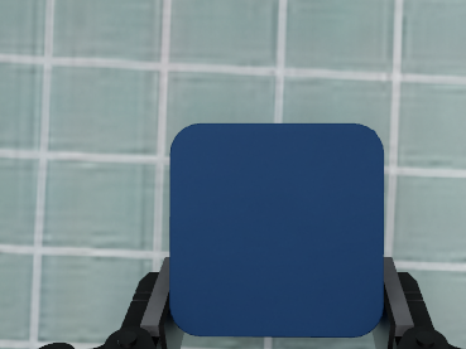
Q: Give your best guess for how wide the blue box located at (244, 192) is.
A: approximately 6.1 centimetres
